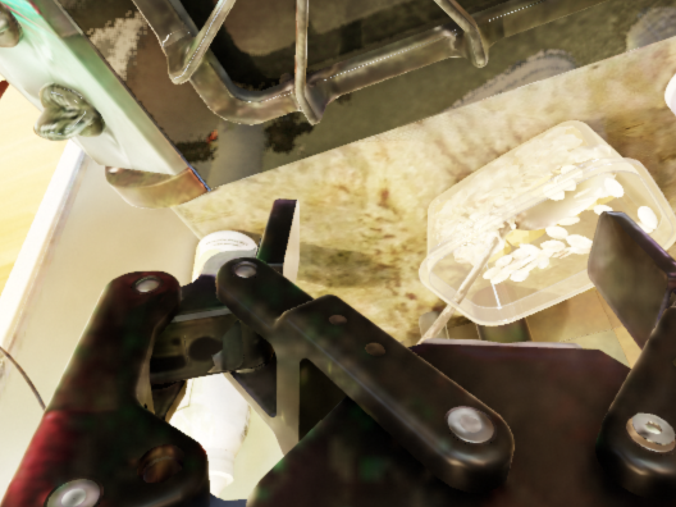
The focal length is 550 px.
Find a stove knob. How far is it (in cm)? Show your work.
Location: (59, 115)
Opposite edges: (43, 110), (103, 119)
Size in the image = √((103 − 43)² + (119 − 110)²) = 61 px
True size ≈ 4.4 cm
Depth = focal length × true size ÷ size in the image = 550 × 4.4 ÷ 61 = 39.7 cm
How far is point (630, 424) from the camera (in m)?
0.076
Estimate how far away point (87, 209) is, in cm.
105.7
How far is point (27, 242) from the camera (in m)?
1.017
